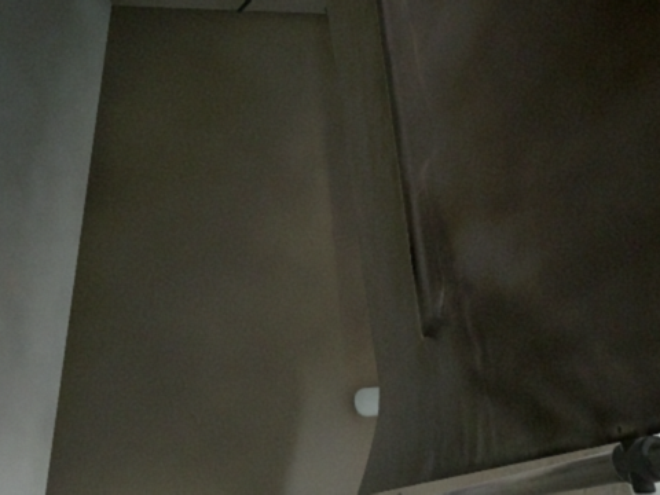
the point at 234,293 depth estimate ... 1.6 metres
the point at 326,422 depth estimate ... 1.5 metres
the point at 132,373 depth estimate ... 1.5 metres
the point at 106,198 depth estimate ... 1.7 metres
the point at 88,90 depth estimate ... 1.7 metres
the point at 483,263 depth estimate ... 0.6 metres
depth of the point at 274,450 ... 1.4 metres
